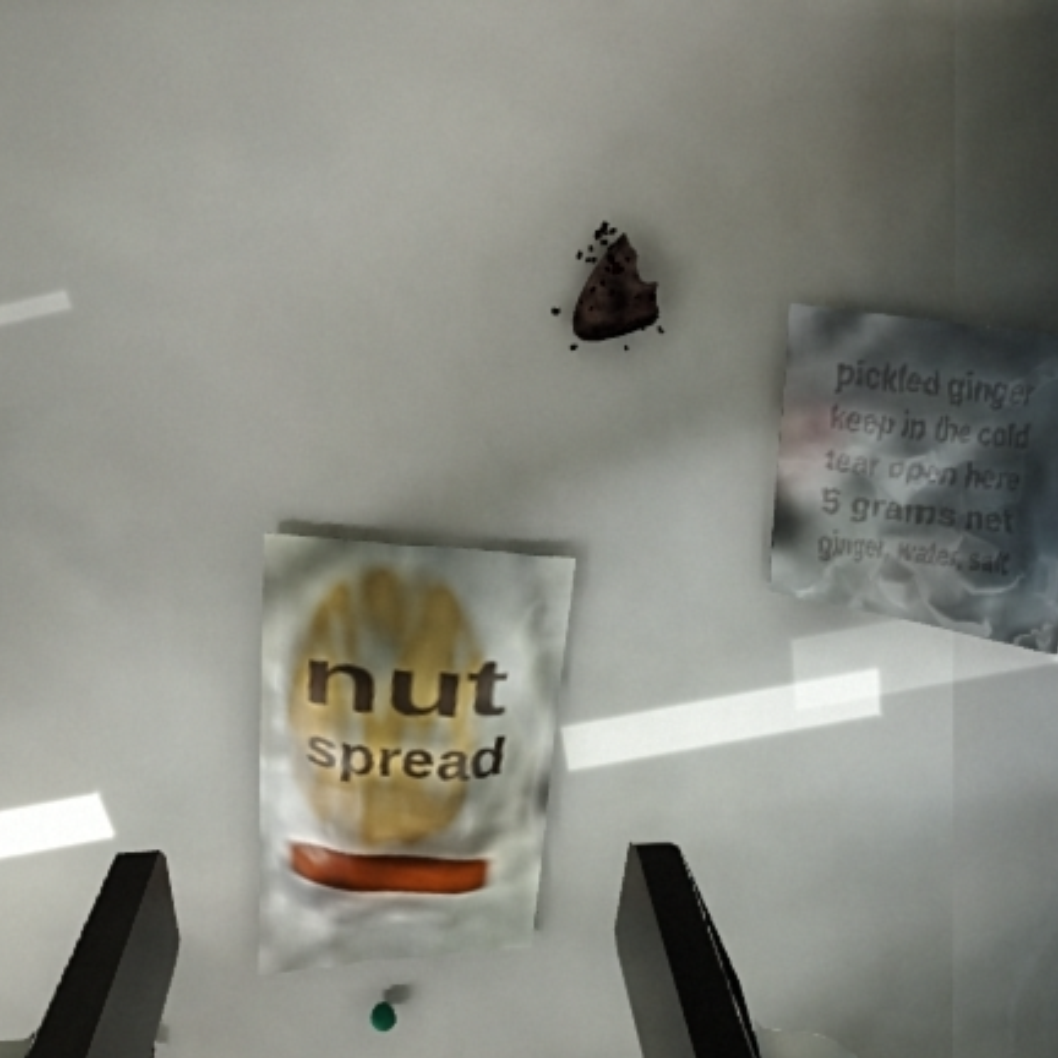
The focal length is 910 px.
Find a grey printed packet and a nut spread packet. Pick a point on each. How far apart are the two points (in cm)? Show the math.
Grey printed packet: pixel (946, 473), depth: about 14.2 cm
Nut spread packet: pixel (454, 770), depth: about 15.6 cm
Gap in the image plane: about 9.1 cm
Depth gap = 15.6 - 14.2 = 1.4 cm
Straight-line distance = sqrt(gap in the image plane^2 + depth gap^2) = sqrt(9.1^2 + 1.4^2) = 9.2 cm
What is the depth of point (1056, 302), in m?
0.14
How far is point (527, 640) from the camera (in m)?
0.15
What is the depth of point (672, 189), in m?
0.13
